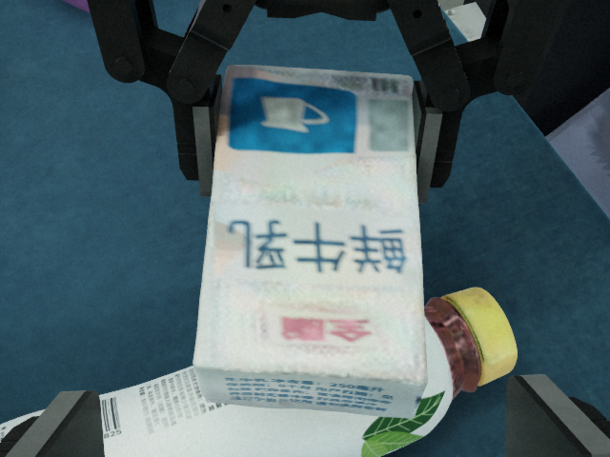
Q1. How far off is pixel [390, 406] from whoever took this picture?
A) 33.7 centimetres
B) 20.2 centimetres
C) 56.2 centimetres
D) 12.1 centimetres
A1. B

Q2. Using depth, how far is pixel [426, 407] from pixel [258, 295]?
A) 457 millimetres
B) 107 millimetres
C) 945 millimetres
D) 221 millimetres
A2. B

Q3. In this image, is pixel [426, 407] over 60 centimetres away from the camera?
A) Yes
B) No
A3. B

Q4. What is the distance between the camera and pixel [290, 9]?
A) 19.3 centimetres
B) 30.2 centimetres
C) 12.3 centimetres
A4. A

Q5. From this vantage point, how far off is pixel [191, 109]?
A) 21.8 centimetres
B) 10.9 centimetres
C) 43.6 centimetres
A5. A

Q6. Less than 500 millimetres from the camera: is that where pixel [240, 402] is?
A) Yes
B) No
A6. A

